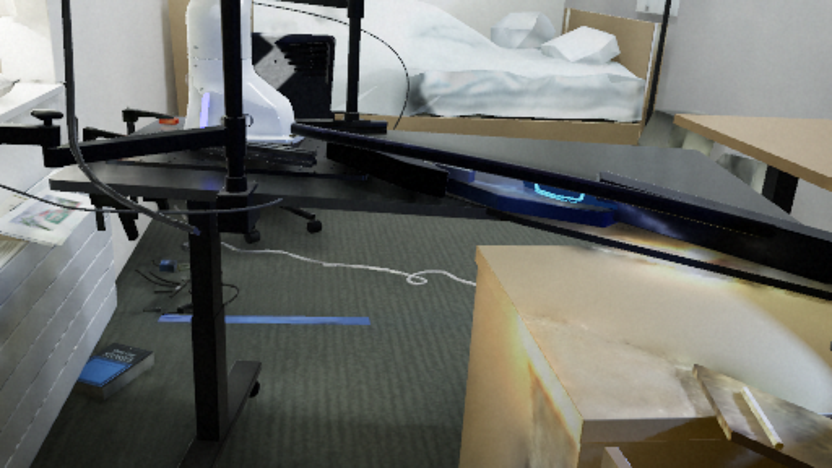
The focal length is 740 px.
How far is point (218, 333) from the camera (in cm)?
156.5
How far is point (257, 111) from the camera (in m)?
1.322
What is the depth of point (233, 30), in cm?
105.4
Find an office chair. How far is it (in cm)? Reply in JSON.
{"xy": [309, 41], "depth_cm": 299.6}
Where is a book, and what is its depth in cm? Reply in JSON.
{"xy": [101, 384], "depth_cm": 191.0}
